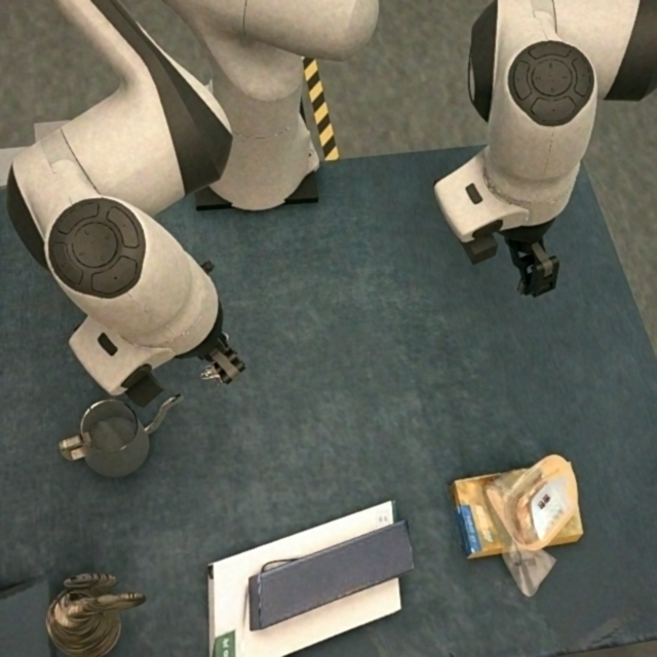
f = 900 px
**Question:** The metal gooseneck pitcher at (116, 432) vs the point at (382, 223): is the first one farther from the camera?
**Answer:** No.

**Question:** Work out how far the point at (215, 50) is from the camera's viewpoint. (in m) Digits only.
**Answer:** 1.002

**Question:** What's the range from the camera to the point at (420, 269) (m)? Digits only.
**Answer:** 1.238

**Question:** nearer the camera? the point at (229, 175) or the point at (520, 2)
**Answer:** point at (520, 2)

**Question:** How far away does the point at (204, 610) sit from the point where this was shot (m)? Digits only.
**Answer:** 1.018

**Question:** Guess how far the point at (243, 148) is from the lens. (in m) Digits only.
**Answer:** 1.140

